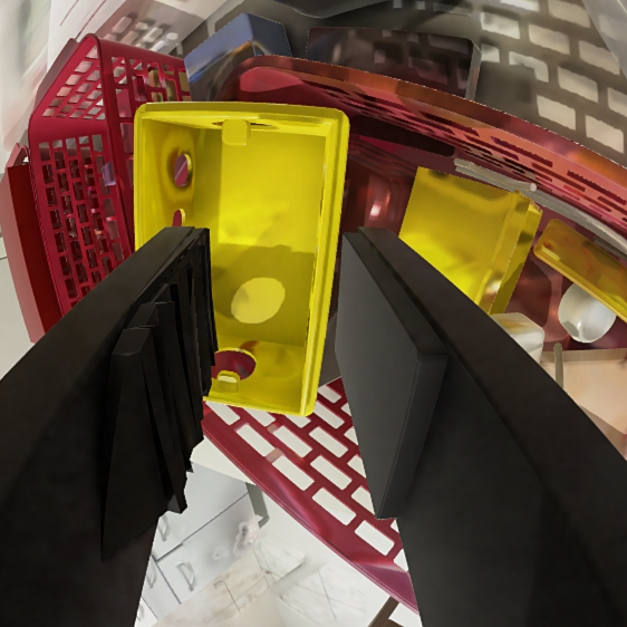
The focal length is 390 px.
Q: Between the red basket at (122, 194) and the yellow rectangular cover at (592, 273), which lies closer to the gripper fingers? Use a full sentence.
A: When the red basket at (122, 194) and the yellow rectangular cover at (592, 273) are compared by distance to the fingertips, the closer is the yellow rectangular cover.
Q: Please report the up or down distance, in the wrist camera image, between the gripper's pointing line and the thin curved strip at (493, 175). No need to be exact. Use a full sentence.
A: In the eye-in-hand camera, the up/down gap between the gripper's aim and the thin curved strip is 1 inch up.
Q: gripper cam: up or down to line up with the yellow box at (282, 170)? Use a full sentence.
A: For the fingers to point right at the yellow box at (282, 170), the wrist-cam view says move up.
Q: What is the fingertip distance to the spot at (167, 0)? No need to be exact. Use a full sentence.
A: The separation between the fingertips and the spot at (167, 0) measures 10 inches.
